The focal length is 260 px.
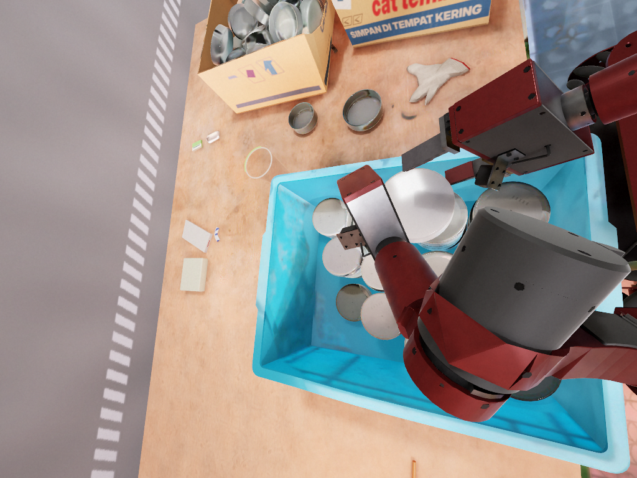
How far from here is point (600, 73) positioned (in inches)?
8.99

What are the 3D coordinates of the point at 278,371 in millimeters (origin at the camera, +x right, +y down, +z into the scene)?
(-78, 259, 515)

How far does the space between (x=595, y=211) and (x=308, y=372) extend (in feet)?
1.715

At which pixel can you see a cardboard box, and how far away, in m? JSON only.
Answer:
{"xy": [259, 83], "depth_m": 0.869}

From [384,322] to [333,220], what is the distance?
0.255m

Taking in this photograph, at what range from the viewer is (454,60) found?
2.304ft

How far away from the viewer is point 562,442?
335mm

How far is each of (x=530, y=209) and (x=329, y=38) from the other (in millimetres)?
776

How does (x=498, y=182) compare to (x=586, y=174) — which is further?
(x=586, y=174)

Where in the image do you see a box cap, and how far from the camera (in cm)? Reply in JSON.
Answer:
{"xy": [219, 56], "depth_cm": 86.9}

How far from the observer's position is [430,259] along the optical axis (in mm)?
503

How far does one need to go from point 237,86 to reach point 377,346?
92.3 centimetres

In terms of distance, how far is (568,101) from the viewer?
0.803 feet

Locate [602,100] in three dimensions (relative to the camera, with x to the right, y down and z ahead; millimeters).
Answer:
(242, -118, 225)

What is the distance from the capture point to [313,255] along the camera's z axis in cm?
75.9

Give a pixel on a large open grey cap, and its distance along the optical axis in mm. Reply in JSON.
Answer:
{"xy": [360, 109], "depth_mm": 808}

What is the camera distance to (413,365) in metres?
0.154

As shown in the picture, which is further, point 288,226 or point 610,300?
point 288,226

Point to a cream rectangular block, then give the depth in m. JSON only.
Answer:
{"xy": [195, 266], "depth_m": 0.961}

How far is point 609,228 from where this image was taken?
344 millimetres

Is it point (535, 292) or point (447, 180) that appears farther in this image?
point (447, 180)
